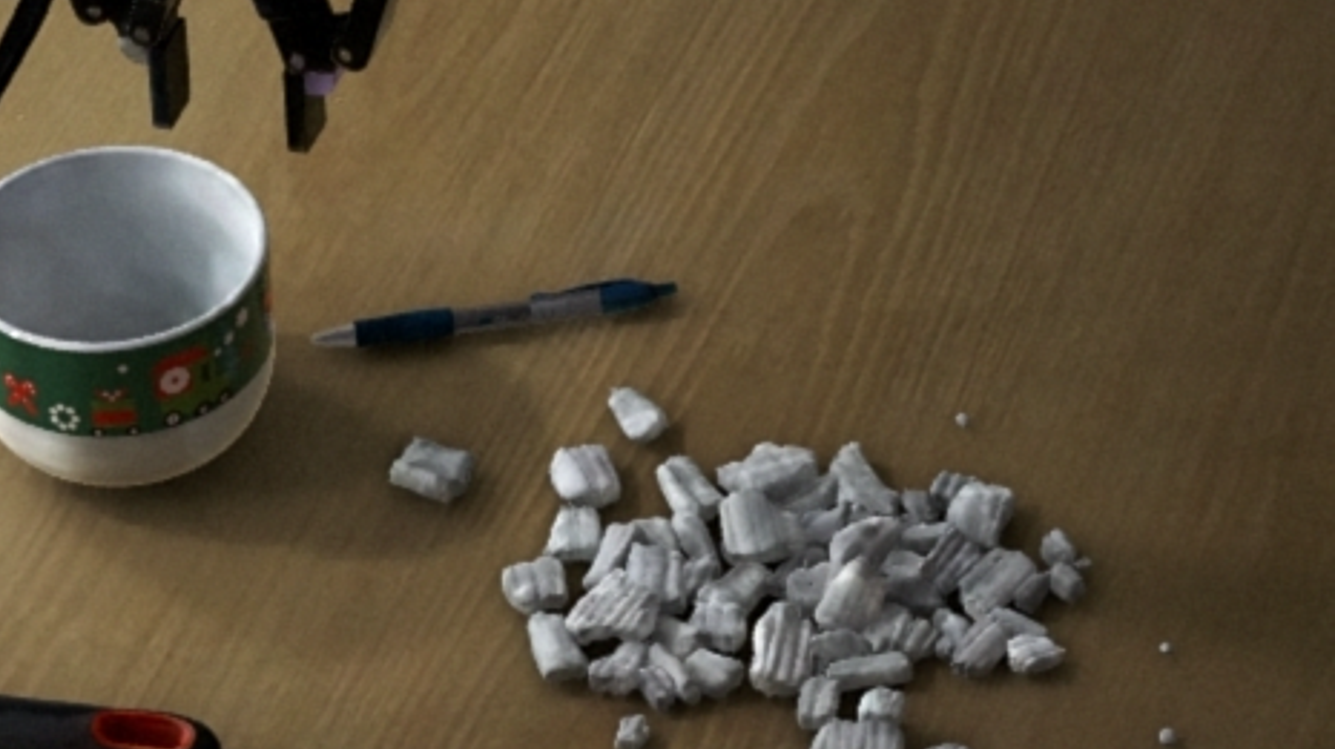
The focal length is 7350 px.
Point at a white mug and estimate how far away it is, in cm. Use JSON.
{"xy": [47, 271], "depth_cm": 282.3}
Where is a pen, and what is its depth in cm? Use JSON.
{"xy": [463, 317], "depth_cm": 283.0}
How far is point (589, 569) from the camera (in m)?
2.733
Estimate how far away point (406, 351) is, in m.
2.833
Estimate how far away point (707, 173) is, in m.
2.899
